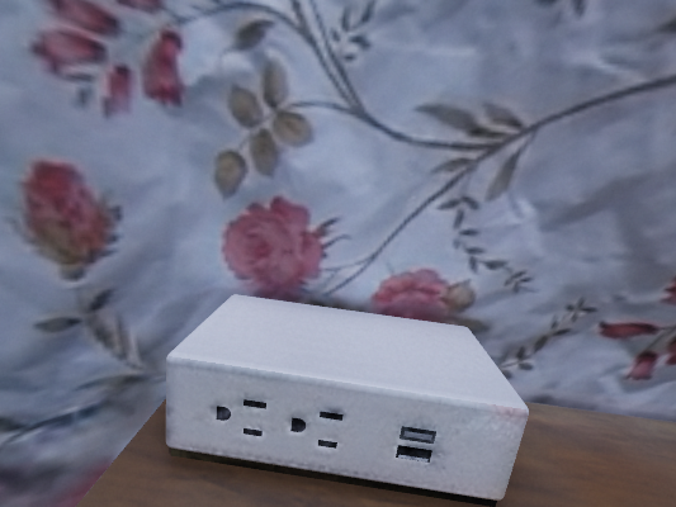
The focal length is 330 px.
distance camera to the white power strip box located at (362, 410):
5 inches
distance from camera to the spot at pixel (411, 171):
7 inches
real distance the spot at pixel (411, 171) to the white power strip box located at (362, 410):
5 inches
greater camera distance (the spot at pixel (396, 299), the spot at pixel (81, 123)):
The spot at pixel (396, 299)
